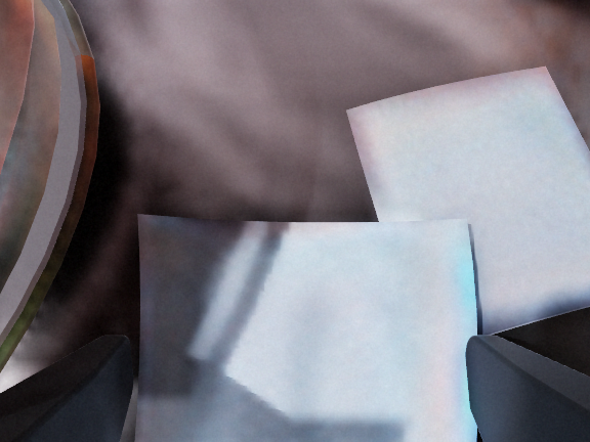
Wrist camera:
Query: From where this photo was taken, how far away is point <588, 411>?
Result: Approximately 5.1 centimetres.
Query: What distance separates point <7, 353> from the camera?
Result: Approximately 7.2 centimetres.
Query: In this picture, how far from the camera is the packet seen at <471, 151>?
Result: Close to 9.0 centimetres.
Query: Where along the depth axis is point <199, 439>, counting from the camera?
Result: It's roughly 7.4 centimetres from the lens.
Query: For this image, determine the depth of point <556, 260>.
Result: It's 8.5 centimetres away.
